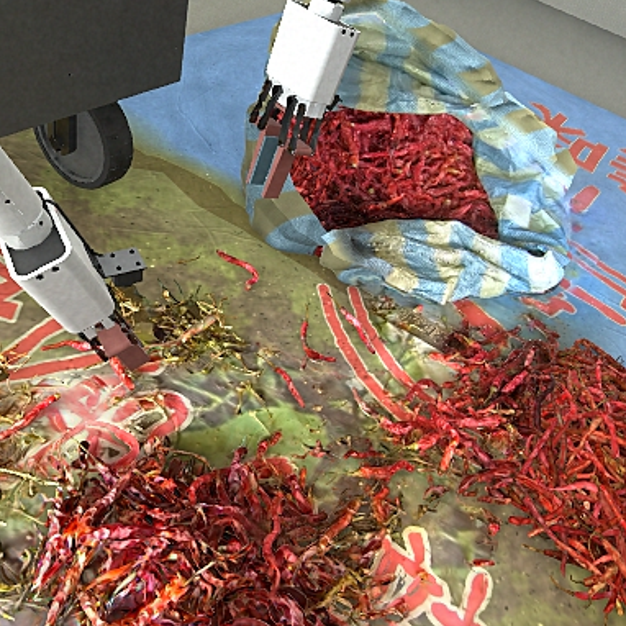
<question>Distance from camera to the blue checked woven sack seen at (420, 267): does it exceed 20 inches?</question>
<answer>yep</answer>
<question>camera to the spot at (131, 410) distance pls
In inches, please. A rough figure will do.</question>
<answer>31</answer>
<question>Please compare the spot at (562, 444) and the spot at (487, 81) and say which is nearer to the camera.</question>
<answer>spot at (562, 444)</answer>
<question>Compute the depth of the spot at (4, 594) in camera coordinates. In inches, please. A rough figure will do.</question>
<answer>25</answer>
